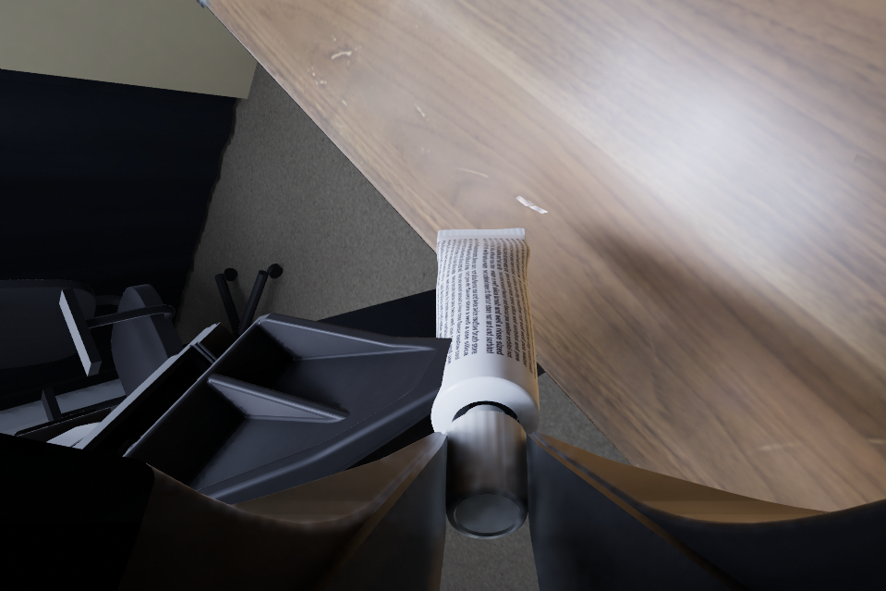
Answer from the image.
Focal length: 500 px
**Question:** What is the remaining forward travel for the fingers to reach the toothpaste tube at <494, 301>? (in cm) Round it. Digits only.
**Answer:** 4

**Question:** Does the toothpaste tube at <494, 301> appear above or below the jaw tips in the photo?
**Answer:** above

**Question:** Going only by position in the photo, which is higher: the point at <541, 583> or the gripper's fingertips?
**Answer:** the gripper's fingertips

